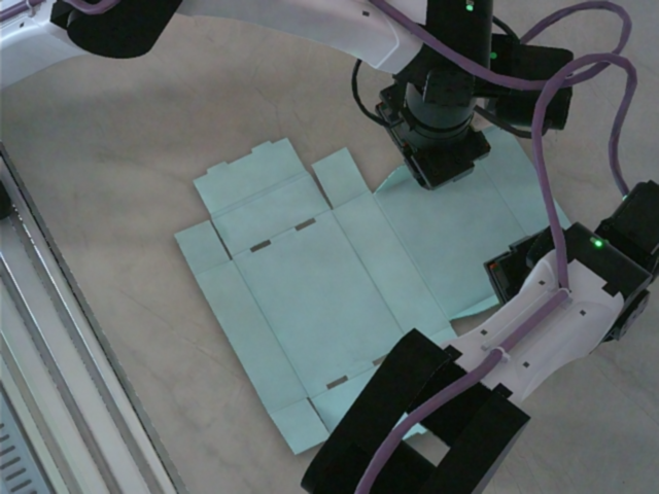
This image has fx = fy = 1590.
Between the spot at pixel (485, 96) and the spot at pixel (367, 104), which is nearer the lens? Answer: spot at pixel (485, 96)
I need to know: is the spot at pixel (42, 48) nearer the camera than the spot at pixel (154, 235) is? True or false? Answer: true
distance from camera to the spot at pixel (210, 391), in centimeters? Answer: 137
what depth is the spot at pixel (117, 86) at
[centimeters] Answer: 148
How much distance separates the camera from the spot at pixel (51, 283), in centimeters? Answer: 142
